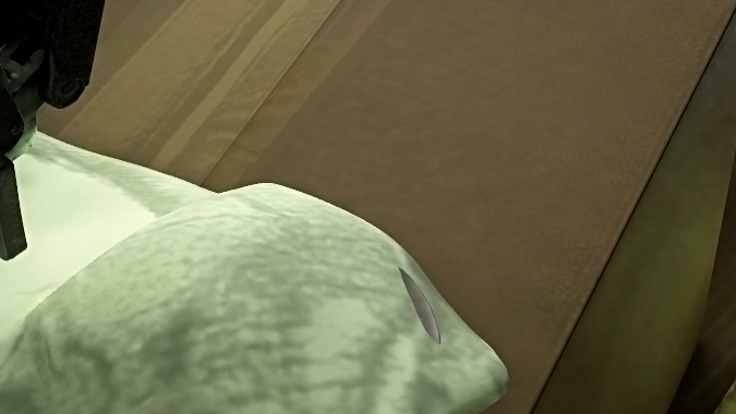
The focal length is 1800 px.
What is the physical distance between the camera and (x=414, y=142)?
1.966ft

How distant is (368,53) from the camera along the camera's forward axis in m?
0.628

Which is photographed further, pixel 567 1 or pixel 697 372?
pixel 697 372

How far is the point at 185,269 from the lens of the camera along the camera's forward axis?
0.488 m

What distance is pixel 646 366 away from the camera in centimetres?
71.9

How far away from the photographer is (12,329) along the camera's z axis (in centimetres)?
49.3

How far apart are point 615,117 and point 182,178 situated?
146mm

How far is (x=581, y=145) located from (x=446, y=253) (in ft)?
0.215

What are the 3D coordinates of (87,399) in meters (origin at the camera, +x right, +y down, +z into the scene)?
(-0.072, 0.049, 0.466)

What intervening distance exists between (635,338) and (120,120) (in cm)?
20.7

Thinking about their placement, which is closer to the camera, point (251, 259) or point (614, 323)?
point (251, 259)

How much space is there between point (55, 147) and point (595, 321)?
0.184 metres

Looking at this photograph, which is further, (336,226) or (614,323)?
(614,323)

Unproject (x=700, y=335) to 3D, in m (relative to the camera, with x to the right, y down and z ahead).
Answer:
(0.160, 0.062, 0.864)

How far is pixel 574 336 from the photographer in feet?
1.804

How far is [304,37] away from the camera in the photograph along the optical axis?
2.078ft

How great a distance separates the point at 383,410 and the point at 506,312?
3.86 inches

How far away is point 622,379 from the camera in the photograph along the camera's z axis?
2.199 ft

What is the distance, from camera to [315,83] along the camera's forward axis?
619 mm

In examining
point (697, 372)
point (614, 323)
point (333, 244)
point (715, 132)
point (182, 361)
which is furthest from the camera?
point (697, 372)

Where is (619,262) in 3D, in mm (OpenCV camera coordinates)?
(82, 18, 584)

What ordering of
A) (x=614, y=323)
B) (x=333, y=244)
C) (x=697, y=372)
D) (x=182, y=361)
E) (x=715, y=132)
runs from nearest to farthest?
(x=182, y=361) < (x=333, y=244) < (x=614, y=323) < (x=715, y=132) < (x=697, y=372)
